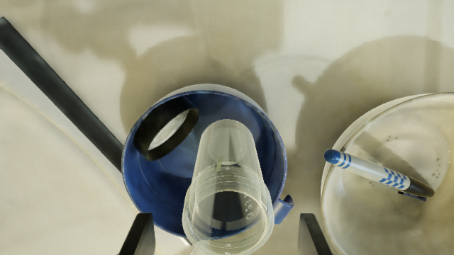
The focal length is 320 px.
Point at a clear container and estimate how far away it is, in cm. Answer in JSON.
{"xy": [228, 204], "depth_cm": 20.1}
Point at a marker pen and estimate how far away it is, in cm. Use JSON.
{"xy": [398, 180], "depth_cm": 22.0}
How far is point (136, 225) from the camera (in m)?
0.137
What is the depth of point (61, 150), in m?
0.251
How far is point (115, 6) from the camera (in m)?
0.220
